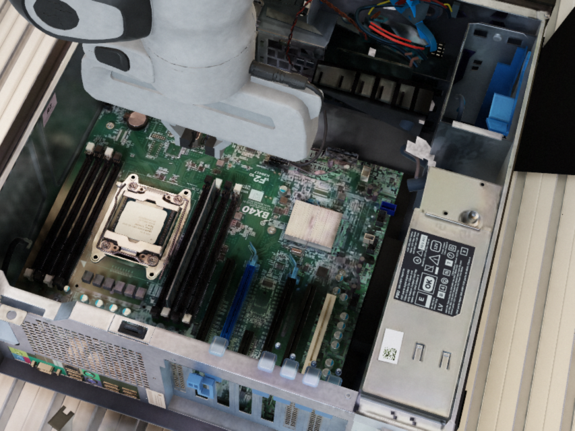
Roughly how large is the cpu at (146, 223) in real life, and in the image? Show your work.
Physical span: about 4.4 cm
Edges: (122, 213), (163, 230)
Span in the image = sqrt((163 - 122)^2 + (230 - 213)^2) = 44 px
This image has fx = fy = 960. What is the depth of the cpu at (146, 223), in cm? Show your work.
Depth = focal length * physical span / span in the image = 960 * 4.4 / 44 = 96.0 cm
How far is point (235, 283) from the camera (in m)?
0.908
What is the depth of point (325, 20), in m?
0.959
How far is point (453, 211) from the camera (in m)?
0.776
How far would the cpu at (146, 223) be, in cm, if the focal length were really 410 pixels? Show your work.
Depth = focal length * physical span / span in the image = 410 * 4.4 / 44 = 41.0 cm
